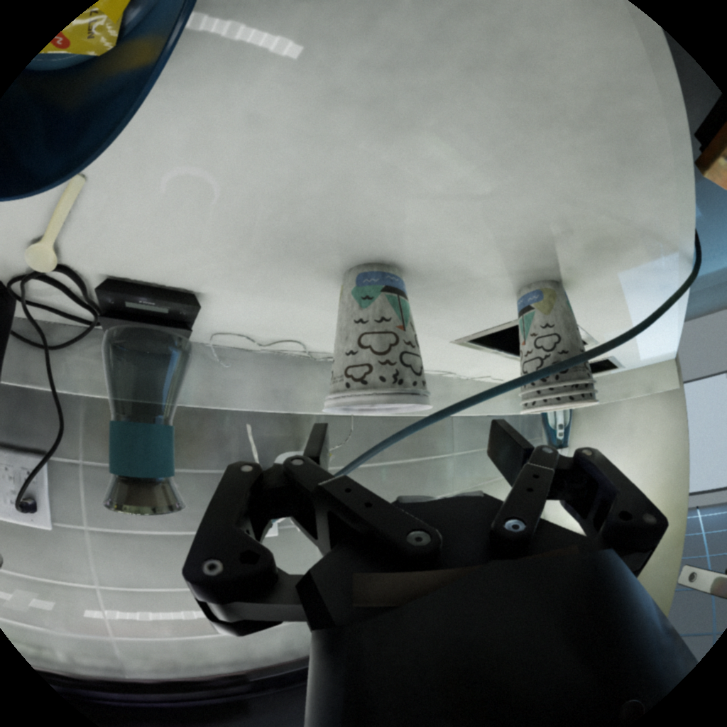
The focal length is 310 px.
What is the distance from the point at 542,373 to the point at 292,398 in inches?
15.84

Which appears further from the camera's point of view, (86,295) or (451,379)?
(451,379)

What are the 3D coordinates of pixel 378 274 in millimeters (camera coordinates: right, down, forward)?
(12, -75, 254)

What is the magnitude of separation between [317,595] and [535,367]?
28.3cm

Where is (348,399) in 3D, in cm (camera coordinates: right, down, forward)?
(-1.1, 2.6, 22.3)

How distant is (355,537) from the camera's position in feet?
0.245

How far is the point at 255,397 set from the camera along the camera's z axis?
19.18 inches

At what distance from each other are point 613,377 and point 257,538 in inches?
48.81

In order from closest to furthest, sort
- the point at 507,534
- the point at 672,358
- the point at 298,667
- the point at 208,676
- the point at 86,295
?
the point at 507,534 → the point at 86,295 → the point at 208,676 → the point at 298,667 → the point at 672,358

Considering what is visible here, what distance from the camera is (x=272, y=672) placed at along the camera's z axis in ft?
1.140

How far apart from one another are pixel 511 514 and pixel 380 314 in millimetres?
190

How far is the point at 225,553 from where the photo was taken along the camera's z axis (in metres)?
0.061

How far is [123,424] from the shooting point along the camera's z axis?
0.894 ft

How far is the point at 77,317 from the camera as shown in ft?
0.971

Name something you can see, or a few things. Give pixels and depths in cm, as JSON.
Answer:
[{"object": "patterned paper cup", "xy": [377, 356], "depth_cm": 22.9}, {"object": "black power cord", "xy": [61, 285], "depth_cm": 21.4}, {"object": "cream spoon", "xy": [45, 263], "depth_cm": 16.9}, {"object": "black coffee scale", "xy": [148, 309], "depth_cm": 27.4}, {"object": "glass coffee maker", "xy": [146, 465], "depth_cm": 27.6}, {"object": "dark teal cable", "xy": [471, 401], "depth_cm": 26.3}]

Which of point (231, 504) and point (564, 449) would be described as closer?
point (231, 504)

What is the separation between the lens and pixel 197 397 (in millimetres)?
429

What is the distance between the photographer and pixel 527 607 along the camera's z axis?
0.086 ft
